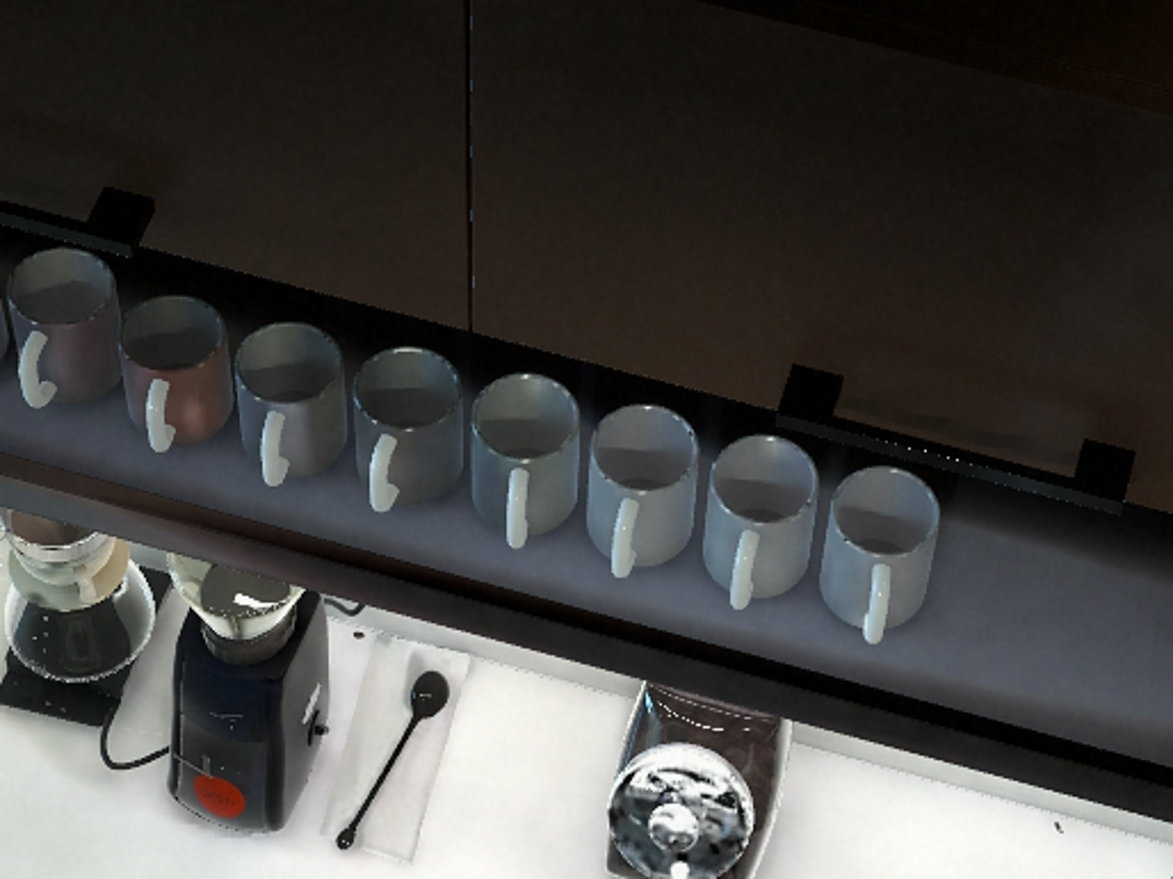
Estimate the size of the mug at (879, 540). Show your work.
Physical size ≈ 12.4 cm
Edges: (862, 627), (894, 468)
Size in pixels = √((894 − 862)² + (627 − 468)²) = 162 px
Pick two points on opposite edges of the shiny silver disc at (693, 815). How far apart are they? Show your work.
Physical size ≈ 13.0 cm
Edges: (607, 815), (753, 815)
Size in pixels = 753 − 607 = 146 px
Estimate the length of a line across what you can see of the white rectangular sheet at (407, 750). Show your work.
Physical size ≈ 9.4 cm
Edges: (347, 733), (441, 760)
Size in pixels = √((441 − 347)² + (760 − 733)²) = 98 px
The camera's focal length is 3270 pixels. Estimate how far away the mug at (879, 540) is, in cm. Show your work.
Distance = focal length × physical size ÷ size in pixels = 3270 × 12.4 ÷ 162 = 250.3 cm
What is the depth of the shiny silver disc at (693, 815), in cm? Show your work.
Distance = focal length × physical size ÷ size in pixels = 3270 × 13.0 ÷ 146 = 291.2 cm
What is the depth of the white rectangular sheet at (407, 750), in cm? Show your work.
Distance = focal length × physical size ÷ size in pixels = 3270 × 9.4 ÷ 98 = 313.7 cm
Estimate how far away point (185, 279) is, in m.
2.57
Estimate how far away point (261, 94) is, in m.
2.00
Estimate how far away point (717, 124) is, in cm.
190.9
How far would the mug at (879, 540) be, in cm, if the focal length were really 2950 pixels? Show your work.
Distance = focal length × physical size ÷ size in pixels = 2950 × 12.4 ÷ 162 = 225.8 cm
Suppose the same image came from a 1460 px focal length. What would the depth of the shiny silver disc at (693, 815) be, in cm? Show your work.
Distance = focal length × physical size ÷ size in pixels = 1460 × 13.0 ÷ 146 = 130.0 cm
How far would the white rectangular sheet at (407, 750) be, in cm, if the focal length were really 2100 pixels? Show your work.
Distance = focal length × physical size ÷ size in pixels = 2100 × 9.4 ÷ 98 = 201.4 cm
